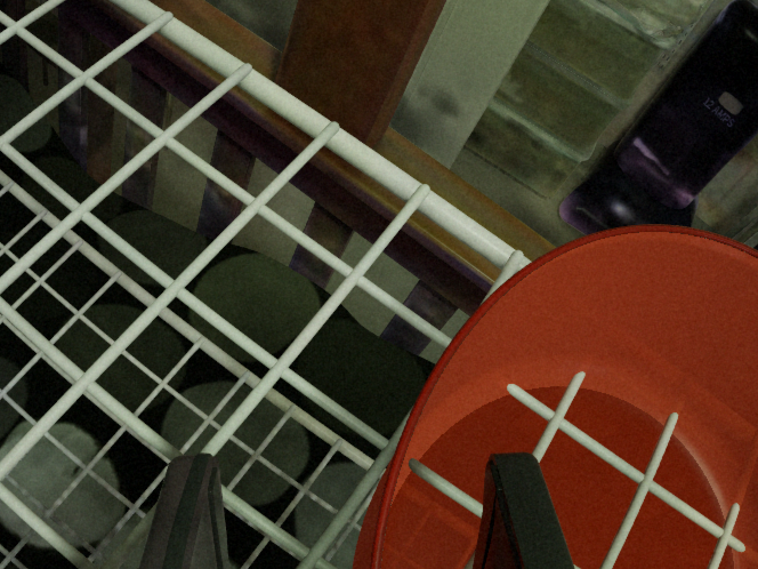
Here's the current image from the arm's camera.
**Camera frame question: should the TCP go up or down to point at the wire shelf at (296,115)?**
Up.

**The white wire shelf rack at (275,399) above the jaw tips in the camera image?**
Yes.

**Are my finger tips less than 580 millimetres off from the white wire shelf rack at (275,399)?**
Yes.

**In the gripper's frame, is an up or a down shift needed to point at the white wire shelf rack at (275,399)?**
Down.

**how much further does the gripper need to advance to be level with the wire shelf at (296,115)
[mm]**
94 millimetres.

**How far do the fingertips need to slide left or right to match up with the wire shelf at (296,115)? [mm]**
Left: 12 millimetres.

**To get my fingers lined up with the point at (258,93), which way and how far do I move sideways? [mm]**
Left: 21 millimetres.

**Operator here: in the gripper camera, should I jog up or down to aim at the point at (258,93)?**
Up.

